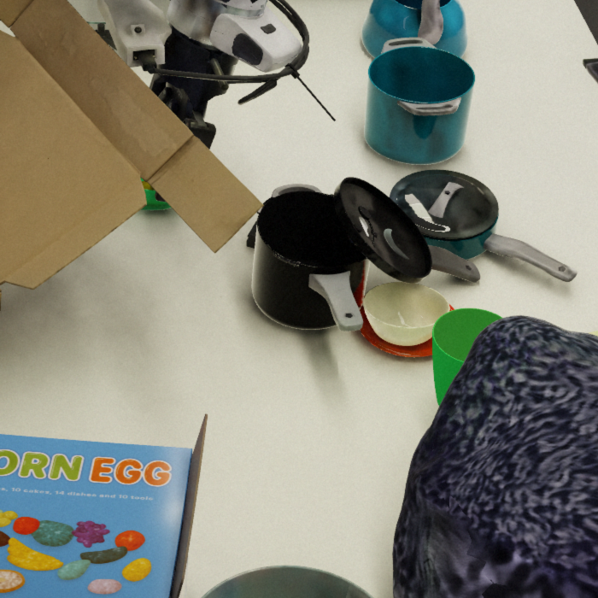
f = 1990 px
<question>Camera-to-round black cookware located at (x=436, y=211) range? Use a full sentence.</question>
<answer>The estimated depth of the round black cookware located at (x=436, y=211) from the camera is 2.0 m.</answer>
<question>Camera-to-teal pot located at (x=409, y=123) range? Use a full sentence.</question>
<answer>The estimated depth of the teal pot located at (x=409, y=123) from the camera is 2.1 m.</answer>
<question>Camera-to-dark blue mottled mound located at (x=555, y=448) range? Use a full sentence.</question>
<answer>The estimated depth of the dark blue mottled mound located at (x=555, y=448) from the camera is 1.6 m.</answer>
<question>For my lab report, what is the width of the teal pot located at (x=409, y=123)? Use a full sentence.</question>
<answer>For the teal pot located at (x=409, y=123), the width is 0.1 m.</answer>
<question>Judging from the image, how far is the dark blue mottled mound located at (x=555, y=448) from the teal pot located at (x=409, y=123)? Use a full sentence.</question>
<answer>Measured in 3D, the distance from the dark blue mottled mound located at (x=555, y=448) to the teal pot located at (x=409, y=123) is 0.6 m.</answer>
